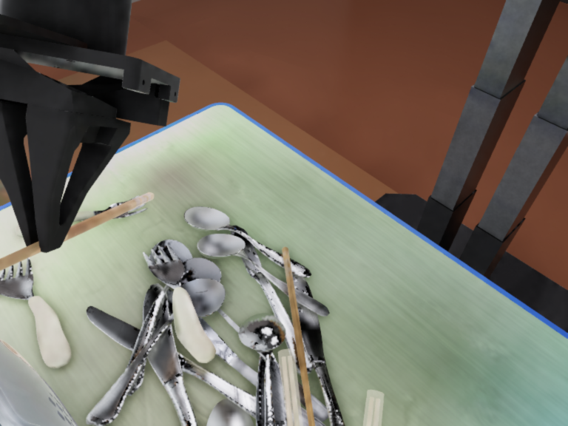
I want to know how far the table knife @ <168, 374> is from the camera. A rough figure will do.
Answer: 41 cm
Tell me how far into the scene the wooden chopstick @ <292, 303> sits, measured from the camera. A rough figure will do.
Answer: 45 cm
Estimate how far from the lens the spoon @ <271, 333> is. A rough figure will do.
Answer: 43 cm
Check whether the distance from the camera to the fork @ <188, 327> is below 80 cm.
Answer: Yes
Along the viewing direction, how far away is the surface at <505, 192>? A rough figure will do.
Answer: 71 cm
